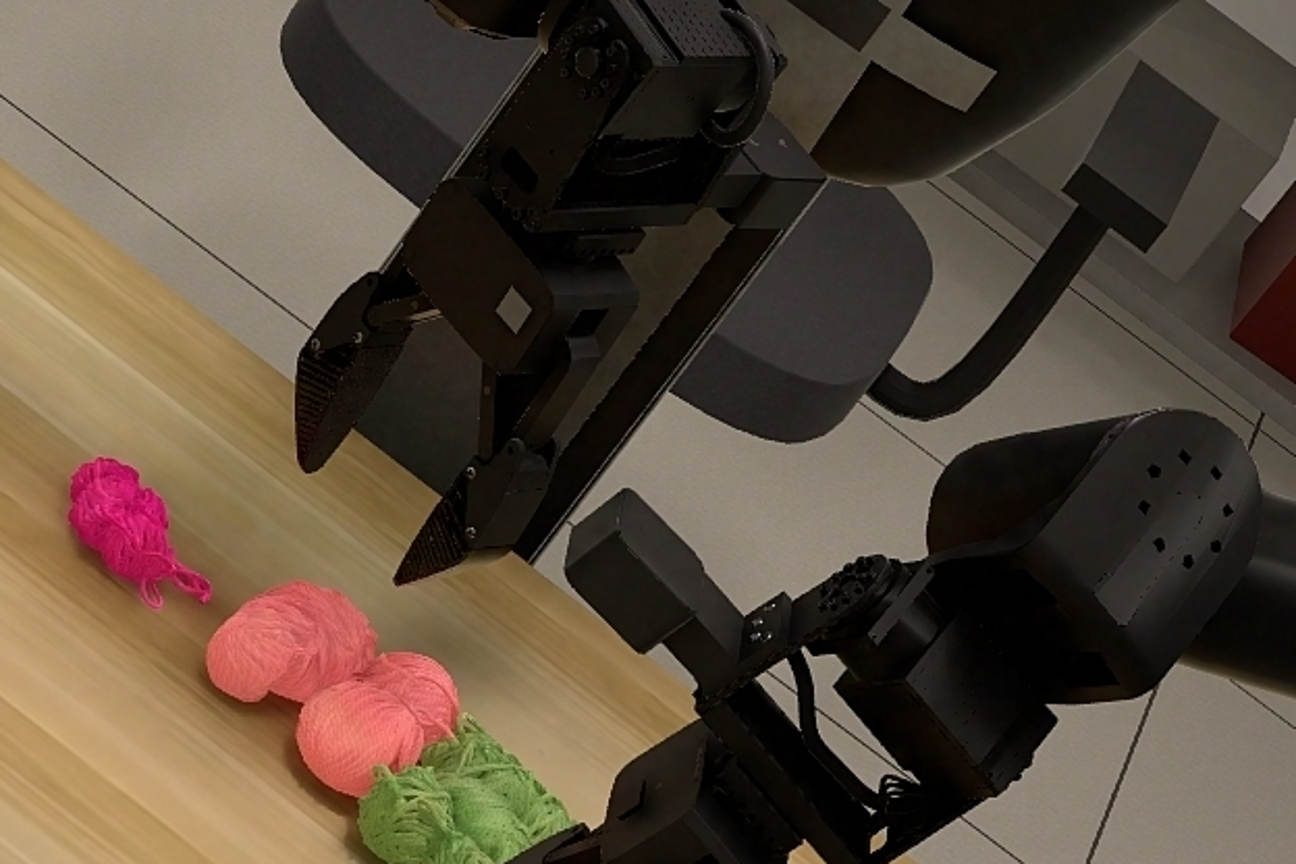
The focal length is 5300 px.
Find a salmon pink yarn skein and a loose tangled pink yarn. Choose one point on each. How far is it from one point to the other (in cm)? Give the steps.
Salmon pink yarn skein: at (283, 651), depth ≈ 222.4 cm
Loose tangled pink yarn: at (109, 493), depth ≈ 226.7 cm
Difference across the image ≈ 10.0 cm
Depth difference = 226.7 − 222.4 = 4.3 cm
Straight-line distance = √(difference across the image² + depth difference²) = √(10.0² + 4.3²) = 10.9 cm
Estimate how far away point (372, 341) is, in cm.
221.1
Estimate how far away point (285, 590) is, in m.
2.260
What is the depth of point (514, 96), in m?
2.536
